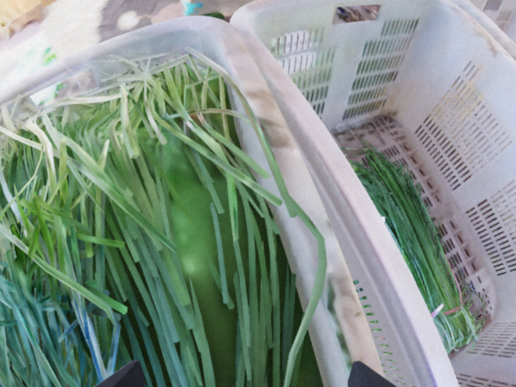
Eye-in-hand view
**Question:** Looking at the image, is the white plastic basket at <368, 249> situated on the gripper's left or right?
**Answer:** right

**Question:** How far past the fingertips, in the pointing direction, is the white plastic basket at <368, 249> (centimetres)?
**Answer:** 12.5 centimetres

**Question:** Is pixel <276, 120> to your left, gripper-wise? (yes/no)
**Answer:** no

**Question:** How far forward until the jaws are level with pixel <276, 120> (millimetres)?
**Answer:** 184 millimetres

